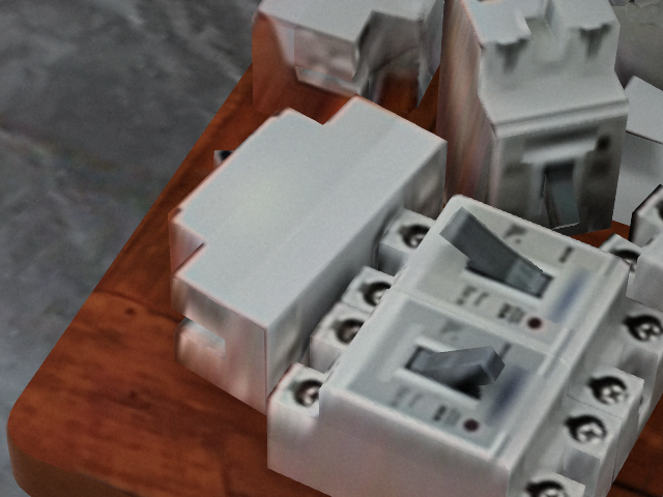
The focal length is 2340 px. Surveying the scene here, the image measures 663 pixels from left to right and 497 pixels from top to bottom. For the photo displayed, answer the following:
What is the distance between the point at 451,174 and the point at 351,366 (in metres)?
0.088

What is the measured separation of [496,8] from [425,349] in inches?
3.28

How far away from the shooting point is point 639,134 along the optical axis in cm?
56.4

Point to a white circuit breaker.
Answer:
(554, 274)

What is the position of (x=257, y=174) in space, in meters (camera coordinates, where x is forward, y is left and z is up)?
(0.554, 0.018, 0.018)

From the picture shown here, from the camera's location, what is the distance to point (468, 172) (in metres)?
0.561

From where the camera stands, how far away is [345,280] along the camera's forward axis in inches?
21.62

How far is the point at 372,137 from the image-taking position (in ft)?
1.846

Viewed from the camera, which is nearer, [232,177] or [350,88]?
[232,177]

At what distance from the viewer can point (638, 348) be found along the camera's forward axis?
52.8 cm

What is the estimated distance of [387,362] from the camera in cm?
50.8

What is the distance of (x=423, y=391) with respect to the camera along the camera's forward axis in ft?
1.648

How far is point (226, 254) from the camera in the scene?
0.538 m

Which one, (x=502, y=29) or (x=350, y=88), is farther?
(x=350, y=88)

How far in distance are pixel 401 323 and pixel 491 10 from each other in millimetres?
77

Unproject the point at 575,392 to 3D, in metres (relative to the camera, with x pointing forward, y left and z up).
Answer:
(0.519, -0.054, -0.032)
